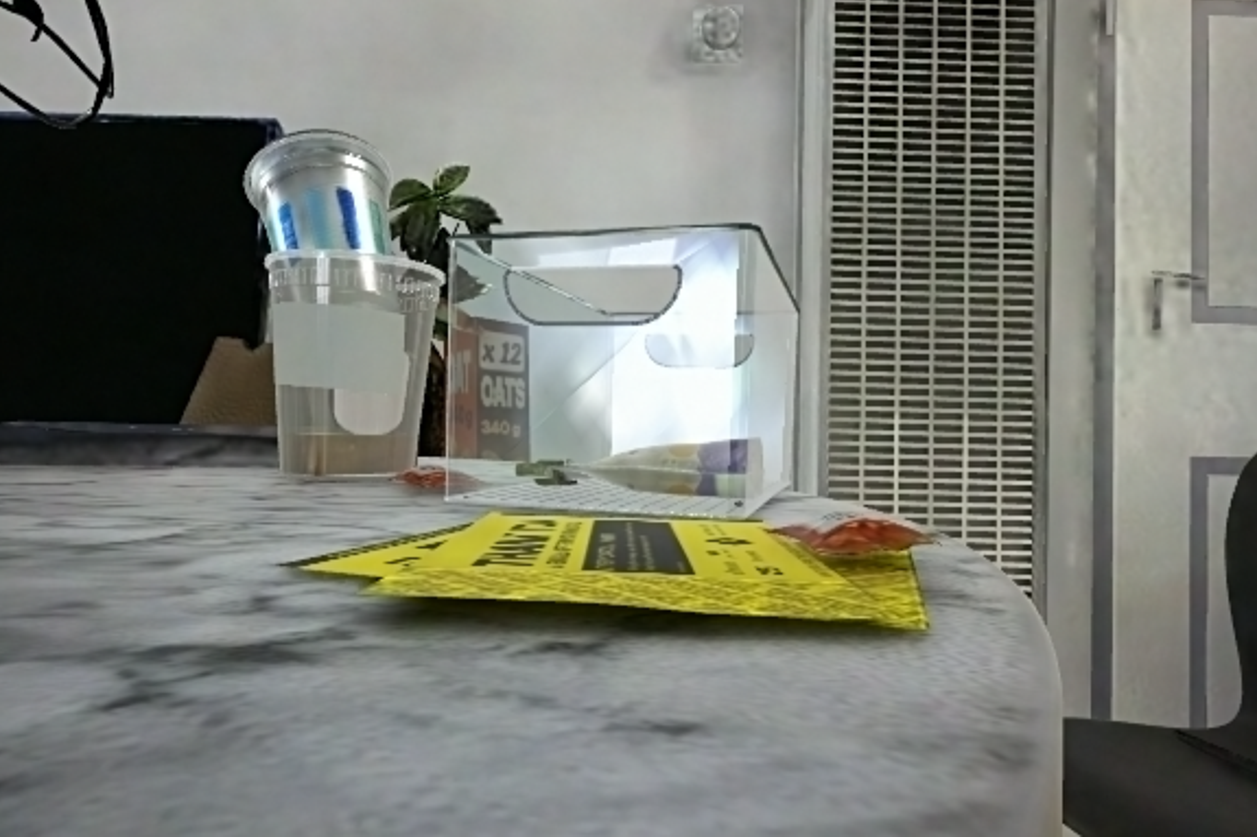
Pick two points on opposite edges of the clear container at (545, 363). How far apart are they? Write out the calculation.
Physical span ≈ 12.6 cm
Opposite edges: (621, 513), (623, 227)
Span in the image = √((623 - 621)² + (513 - 227)²) = 286 px
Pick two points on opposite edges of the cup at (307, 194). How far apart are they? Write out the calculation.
Physical span ≈ 8.8 cm
Opposite edges: (251, 192), (388, 197)
Span in the image = √((388 - 251)² + (197 - 192)²) = 137 px
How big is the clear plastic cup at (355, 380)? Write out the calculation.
Physical span ≈ 14.1 cm
Opposite edges: (355, 251), (355, 480)
Span in the image = 480 - 251 = 229 px
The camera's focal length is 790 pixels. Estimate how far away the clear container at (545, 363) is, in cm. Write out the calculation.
Distance from the camera = focal length × physical span / span in the image = 790 × 12.6 / 286 = 34.8 cm
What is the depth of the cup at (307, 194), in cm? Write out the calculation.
Distance from the camera = focal length × physical span / span in the image = 790 × 8.8 / 137 = 50.7 cm
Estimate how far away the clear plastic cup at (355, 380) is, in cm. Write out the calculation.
Distance from the camera = focal length × physical span / span in the image = 790 × 14.1 / 229 = 48.6 cm
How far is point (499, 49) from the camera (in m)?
1.41
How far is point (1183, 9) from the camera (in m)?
1.44
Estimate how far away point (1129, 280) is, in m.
1.42
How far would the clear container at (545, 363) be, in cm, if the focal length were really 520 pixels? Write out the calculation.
Distance from the camera = focal length × physical span / span in the image = 520 × 12.6 / 286 = 22.9 cm
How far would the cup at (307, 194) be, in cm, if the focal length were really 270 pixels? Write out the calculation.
Distance from the camera = focal length × physical span / span in the image = 270 × 8.8 / 137 = 17.3 cm
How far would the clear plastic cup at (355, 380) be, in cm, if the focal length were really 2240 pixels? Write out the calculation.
Distance from the camera = focal length × physical span / span in the image = 2240 × 14.1 / 229 = 137.9 cm
